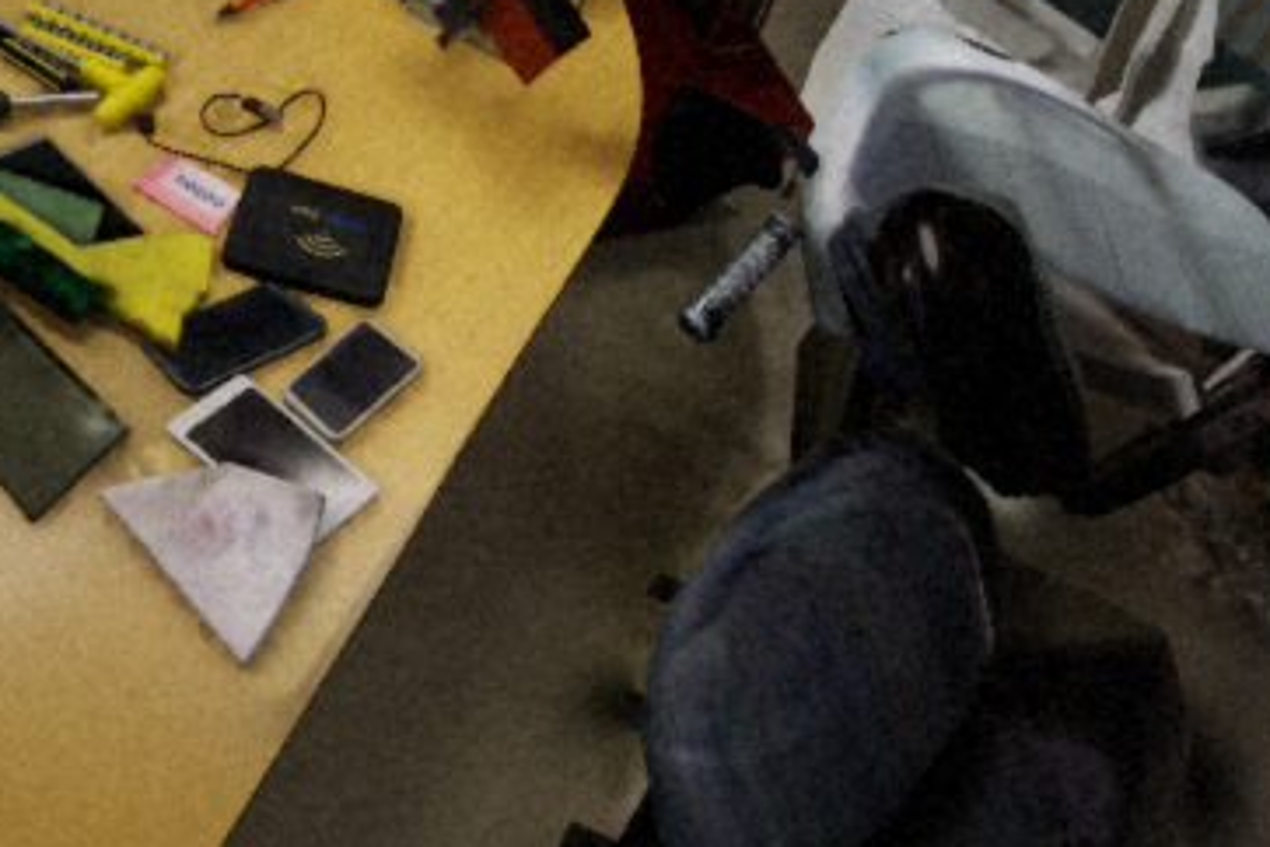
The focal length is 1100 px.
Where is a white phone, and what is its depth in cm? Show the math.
Position in the image: (260, 442)
Edge pixels: (200, 399), (345, 521)
Size in pixels = sqrt((345 - 200)^2 + (521 - 399)^2) = 189 px
Real size ≈ 14.1 cm
Depth = focal length * real size / size in pixels = 1100 * 14.1 / 189 = 82.1 cm
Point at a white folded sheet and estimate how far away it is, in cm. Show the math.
Position in the image: (194, 540)
Edge pixels: (171, 580), (288, 483)
Size in pixels = sqrt((288 - 171)^2 + (580 - 483)^2) = 152 px
Real size ≈ 10.1 cm
Depth = focal length * real size / size in pixels = 1100 * 10.1 / 152 = 73.1 cm
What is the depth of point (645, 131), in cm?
172.4
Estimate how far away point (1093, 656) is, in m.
1.315
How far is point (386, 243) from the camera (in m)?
0.923
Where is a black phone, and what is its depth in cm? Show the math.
Position in the image: (267, 327)
Edge pixels: (161, 370), (304, 304)
Size in pixels = sqrt((304 - 161)^2 + (370 - 304)^2) = 157 px
Real size ≈ 11.9 cm
Depth = focal length * real size / size in pixels = 1100 * 11.9 / 157 = 83.4 cm
